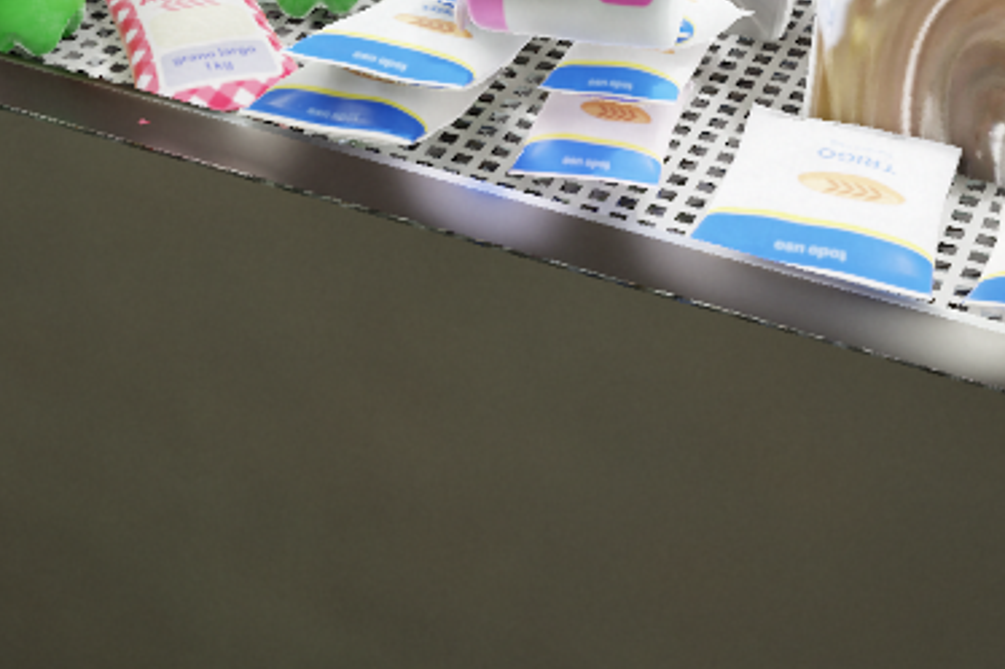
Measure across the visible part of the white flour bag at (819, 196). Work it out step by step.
True span: about 14.9 cm
Edges: (725, 175), (940, 223)
Span in the image = sqrt((940 - 725)^2 + (223 - 175)^2) = 220 px
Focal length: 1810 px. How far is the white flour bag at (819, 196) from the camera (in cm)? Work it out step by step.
Depth = focal length * true span / span in the image = 1810 * 14.9 / 220 = 122.6 cm
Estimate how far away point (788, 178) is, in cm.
123.8
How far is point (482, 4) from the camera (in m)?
1.247
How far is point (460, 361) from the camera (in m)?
1.337
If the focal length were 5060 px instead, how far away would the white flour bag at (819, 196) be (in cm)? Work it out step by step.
Depth = focal length * true span / span in the image = 5060 * 14.9 / 220 = 342.7 cm
